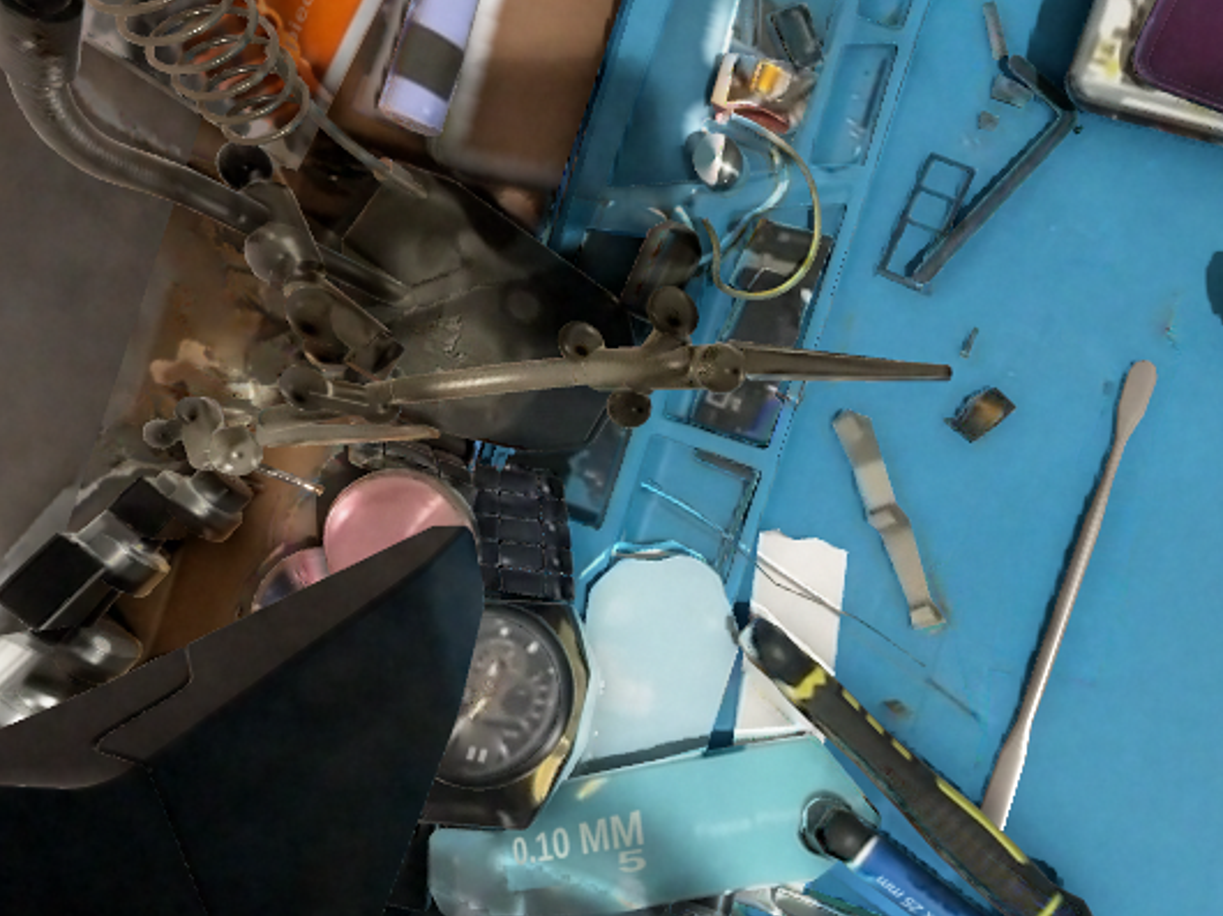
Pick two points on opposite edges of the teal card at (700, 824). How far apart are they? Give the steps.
Actual size ≈ 12.2 cm
Edge pixels: (427, 869), (867, 798)
Apparent size = √((867 - 427)² + (869 - 798)²) = 446 px
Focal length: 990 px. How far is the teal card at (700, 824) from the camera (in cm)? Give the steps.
Depth = focal length · actual size / apparent size = 990 · 12.2 / 446 = 27.1 cm
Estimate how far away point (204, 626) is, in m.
0.28
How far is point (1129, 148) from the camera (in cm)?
27.5
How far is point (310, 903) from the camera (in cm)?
7.7
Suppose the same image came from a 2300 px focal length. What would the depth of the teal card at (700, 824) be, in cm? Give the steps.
Depth = focal length · actual size / apparent size = 2300 · 12.2 / 446 = 62.9 cm
